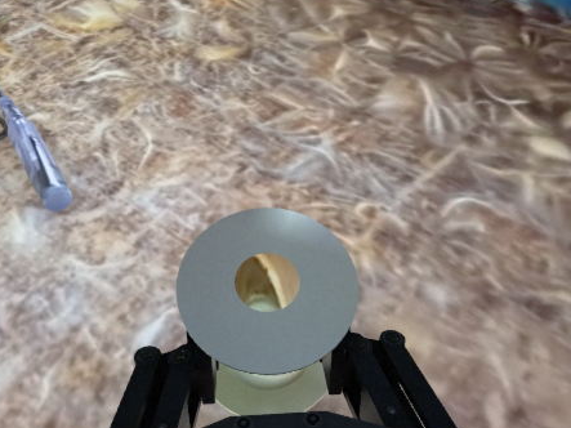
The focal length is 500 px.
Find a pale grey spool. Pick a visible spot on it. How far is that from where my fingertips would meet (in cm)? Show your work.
Where the fingertips would meet: at (265, 307), depth ≈ 17.4 cm
Pale grey spool: at (263, 298), depth ≈ 17.4 cm
Ahead = object depth - fingertip depth = 17.4 - 17.4 = 0.0 cm
Right of the fingertips ≈ -0.1 cm
Down from the fingertips ≈ -0.3 cm
Total distance = √(ahead² + right² + down²) = √(0.0² + (-0.1)² + (-0.3)²) = 0.3 cm
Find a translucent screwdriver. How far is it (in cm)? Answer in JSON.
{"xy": [31, 160], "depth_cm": 24.2}
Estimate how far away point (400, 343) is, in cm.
14.4
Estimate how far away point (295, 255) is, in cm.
15.0
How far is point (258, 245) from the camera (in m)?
0.152
